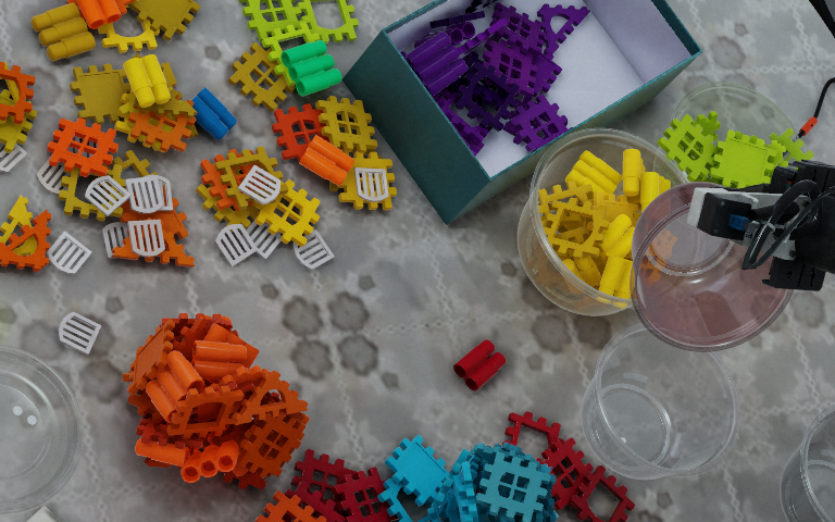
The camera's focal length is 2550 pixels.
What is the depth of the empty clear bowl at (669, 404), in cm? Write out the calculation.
Physical size ≈ 14.3 cm
Edge pixels: (589, 382), (735, 439)
Apparent size = √((735 - 589)² + (439 - 382)²) = 157 px
Depth = focal length × physical size / apparent size = 2550 × 14.3 / 157 = 232.3 cm
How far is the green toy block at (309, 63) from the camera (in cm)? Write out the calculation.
Physical size ≈ 4.4 cm
Edge pixels: (300, 45), (322, 89)
Apparent size = √((322 - 300)² + (89 - 45)²) = 49 px
Depth = focal length × physical size / apparent size = 2550 × 4.4 / 49 = 229.0 cm
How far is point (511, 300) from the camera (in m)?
2.299
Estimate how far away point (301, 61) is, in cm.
228.1
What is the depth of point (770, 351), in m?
2.388
